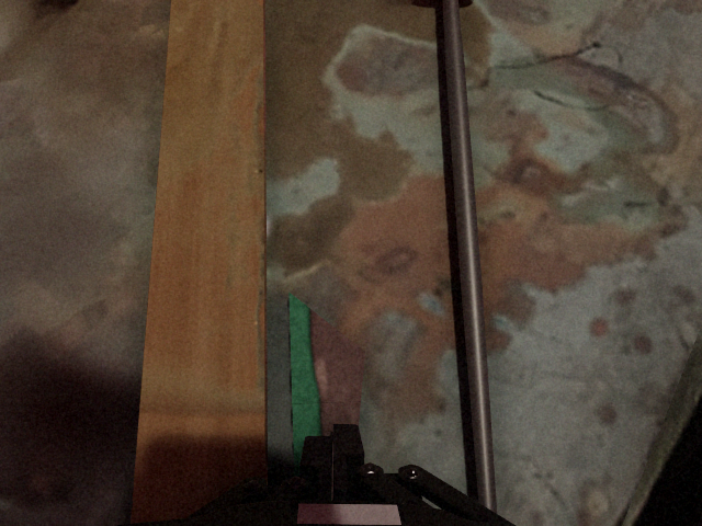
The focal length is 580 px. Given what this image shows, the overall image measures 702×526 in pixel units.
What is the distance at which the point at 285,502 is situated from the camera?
0.12 metres

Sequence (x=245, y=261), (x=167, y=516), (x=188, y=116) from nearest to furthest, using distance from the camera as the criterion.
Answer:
(x=167, y=516), (x=245, y=261), (x=188, y=116)

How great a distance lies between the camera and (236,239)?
0.19 meters

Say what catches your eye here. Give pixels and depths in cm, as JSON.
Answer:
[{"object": "long wooden batten", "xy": [212, 89], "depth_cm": 21.1}]

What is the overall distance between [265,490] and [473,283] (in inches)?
3.55

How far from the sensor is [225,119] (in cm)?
20.6

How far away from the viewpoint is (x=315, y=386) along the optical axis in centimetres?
17.8

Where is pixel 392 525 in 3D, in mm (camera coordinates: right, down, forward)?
(8, 50, 111)

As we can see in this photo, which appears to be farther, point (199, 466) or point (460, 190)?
point (460, 190)

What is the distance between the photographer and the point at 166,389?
0.554 ft

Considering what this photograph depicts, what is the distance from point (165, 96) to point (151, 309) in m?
0.08

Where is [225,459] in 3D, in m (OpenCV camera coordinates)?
(-0.036, 0.056, 0.162)

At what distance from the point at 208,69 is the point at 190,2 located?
0.04 metres

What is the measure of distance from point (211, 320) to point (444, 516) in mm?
94

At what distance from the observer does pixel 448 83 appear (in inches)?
8.66

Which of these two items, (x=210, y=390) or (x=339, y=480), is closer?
(x=339, y=480)

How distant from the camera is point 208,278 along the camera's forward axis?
182 millimetres

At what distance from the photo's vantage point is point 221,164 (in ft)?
0.65
